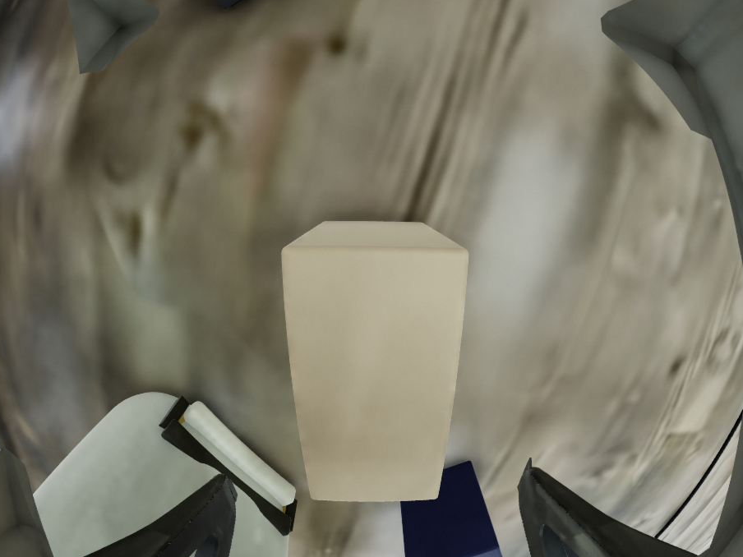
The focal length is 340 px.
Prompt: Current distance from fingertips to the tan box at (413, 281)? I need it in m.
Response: About 0.067 m.

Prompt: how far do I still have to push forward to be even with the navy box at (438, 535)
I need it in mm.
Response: About 53 mm.

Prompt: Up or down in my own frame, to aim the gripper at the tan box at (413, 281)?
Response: Up.

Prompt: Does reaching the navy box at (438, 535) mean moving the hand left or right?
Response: Right.

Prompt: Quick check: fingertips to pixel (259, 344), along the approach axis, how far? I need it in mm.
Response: About 119 mm.

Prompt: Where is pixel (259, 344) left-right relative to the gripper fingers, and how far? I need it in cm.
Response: 7.6 cm to the left.

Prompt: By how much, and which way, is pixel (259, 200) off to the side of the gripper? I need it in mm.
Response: 67 mm to the left.

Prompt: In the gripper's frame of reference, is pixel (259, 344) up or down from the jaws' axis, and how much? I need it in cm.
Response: 1.1 cm down.

